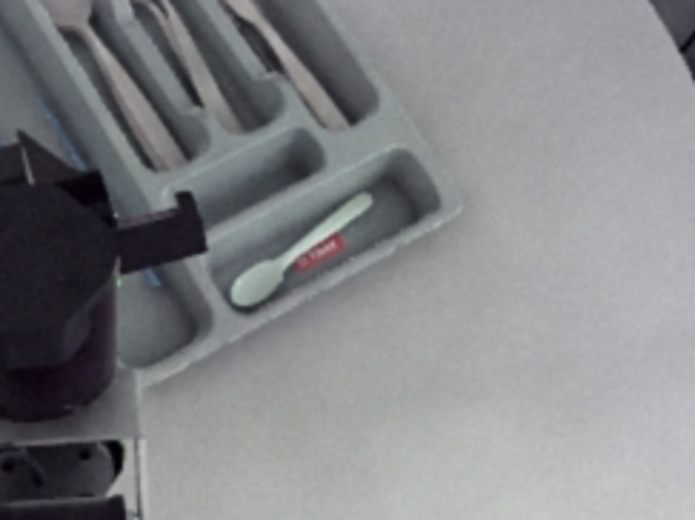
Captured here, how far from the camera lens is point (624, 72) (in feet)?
3.36

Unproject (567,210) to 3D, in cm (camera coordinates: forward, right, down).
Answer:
(96.0, 16.9, -3.9)

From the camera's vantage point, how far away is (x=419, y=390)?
34.49 inches

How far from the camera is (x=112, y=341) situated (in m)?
0.41

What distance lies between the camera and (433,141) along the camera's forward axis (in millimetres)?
962

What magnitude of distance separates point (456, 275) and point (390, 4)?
242 millimetres

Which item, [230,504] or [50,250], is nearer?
[50,250]

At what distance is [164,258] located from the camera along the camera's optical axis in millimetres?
532

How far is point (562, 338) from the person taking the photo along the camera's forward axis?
0.91 metres

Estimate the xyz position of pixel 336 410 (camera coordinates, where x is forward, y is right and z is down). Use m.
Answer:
(0.858, -0.008, 0.104)

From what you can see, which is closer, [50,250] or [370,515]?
[50,250]

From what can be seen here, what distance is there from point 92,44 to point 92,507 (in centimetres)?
57.1

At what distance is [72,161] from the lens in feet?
2.92

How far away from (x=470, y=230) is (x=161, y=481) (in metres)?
0.30

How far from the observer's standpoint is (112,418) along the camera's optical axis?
0.41 metres

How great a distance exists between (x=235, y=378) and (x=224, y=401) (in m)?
0.02
